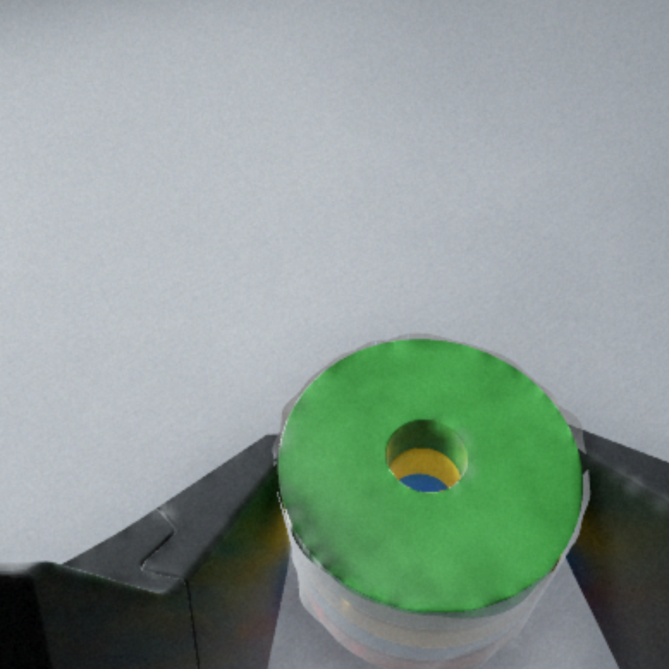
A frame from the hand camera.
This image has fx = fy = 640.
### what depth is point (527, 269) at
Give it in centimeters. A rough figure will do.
19cm

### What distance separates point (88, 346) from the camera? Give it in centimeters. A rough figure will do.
18cm

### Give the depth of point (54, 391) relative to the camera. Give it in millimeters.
168mm

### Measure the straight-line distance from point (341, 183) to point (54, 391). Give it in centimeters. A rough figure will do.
11cm

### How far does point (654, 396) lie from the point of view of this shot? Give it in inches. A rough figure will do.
6in

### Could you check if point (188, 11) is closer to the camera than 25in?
yes

